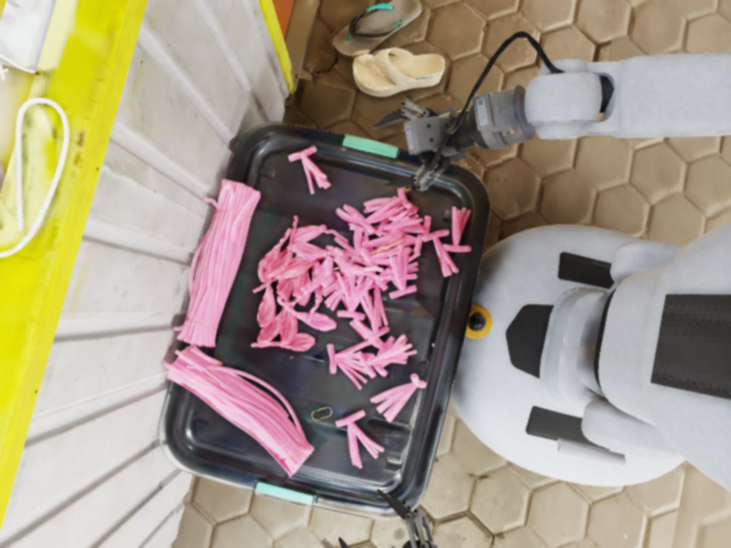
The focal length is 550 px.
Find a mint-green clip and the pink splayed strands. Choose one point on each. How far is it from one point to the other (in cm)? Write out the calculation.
Mint-green clip: pixel (260, 489), depth ≈ 98.3 cm
Pink splayed strands: pixel (446, 271), depth ≈ 102.0 cm
Offset across the image ≈ 52.0 cm
Depth offset = 102.0 - 98.3 = 3.7 cm
Straight-line distance = √(offset across the image² + depth offset²) = √(52.0² + 3.7²) = 52.1 cm
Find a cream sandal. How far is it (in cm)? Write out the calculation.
Pixel: (374, 69)
Edges: (355, 80), (443, 58)
Apparent span = √((443 - 355)² + (80 - 58)²) = 91 px
Physical span ≈ 23.9 cm
Depth = focal length · physical span / apparent span = 550 · 23.9 / 91 = 144.5 cm
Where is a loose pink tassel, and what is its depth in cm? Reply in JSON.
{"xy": [371, 314], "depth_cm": 99.2}
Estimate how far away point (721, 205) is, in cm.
146.4
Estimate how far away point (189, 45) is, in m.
0.761
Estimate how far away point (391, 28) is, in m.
1.469
